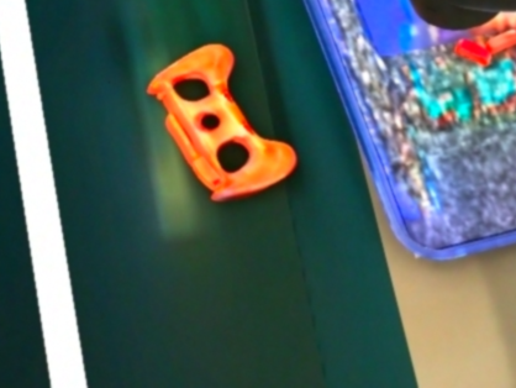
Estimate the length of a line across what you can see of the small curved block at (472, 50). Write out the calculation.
Physical size ~ 3.3 cm
Edges: (456, 43), (490, 59)
Size in pixels = sqrt((490 - 456)**2 + (59 - 43)**2) = 38 px
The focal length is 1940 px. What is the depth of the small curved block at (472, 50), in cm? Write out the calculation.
Distance from the camera = focal length * physical size / size in pixels = 1940 * 3.3 / 38 = 168.5 cm
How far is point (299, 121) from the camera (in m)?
1.71
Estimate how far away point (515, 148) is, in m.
1.71
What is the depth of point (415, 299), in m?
1.63
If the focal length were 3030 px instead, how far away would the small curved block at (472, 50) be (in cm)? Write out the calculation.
Distance from the camera = focal length * physical size / size in pixels = 3030 * 3.3 / 38 = 263.1 cm
